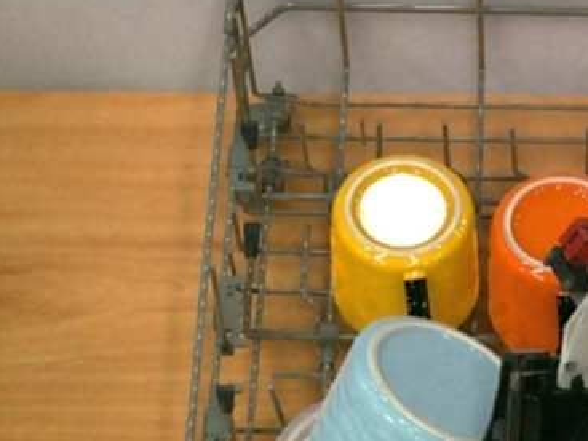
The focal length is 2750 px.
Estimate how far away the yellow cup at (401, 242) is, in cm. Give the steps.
True size ≈ 8.5 cm
Endpoints: (330, 245), (475, 240)
Size in the image = √((475 - 330)² + (245 - 240)²) = 145 px
Distance = focal length × true size / size in the image = 2750 × 8.5 / 145 = 161.2 cm
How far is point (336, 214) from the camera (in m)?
1.613
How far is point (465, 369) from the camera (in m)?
1.403
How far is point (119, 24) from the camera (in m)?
1.760
